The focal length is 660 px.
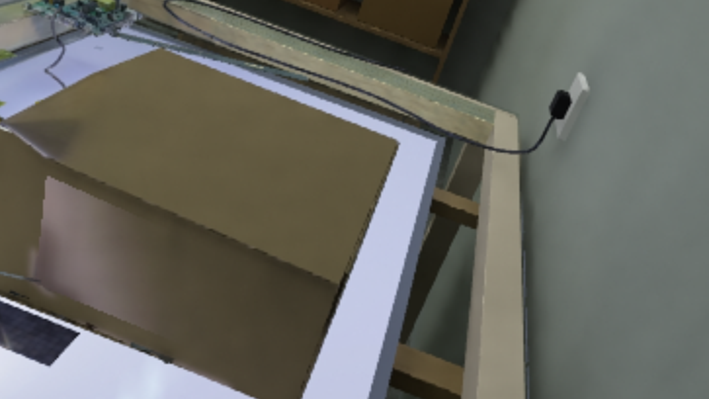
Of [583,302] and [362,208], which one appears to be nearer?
[362,208]

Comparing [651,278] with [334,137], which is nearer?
[651,278]

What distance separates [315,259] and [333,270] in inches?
0.62

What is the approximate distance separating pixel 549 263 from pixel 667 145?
275 mm

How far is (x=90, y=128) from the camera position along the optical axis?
525mm

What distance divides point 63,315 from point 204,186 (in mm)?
178

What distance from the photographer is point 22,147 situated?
49.4 cm

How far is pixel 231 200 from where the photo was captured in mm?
498

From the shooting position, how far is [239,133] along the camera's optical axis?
0.593 m

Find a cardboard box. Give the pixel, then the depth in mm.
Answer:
(106, 208), 497 mm

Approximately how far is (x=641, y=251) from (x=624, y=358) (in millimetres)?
103

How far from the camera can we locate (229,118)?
0.613 metres

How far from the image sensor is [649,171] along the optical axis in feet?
2.105

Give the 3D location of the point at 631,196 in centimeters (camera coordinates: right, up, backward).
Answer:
(27.9, 0.3, -66.2)

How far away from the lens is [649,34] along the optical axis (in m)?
0.809

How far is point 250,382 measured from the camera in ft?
1.768

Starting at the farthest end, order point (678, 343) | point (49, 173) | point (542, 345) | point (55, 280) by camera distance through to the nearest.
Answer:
point (542, 345) → point (55, 280) → point (49, 173) → point (678, 343)

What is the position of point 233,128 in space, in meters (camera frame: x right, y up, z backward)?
(-0.110, 0.065, -0.599)
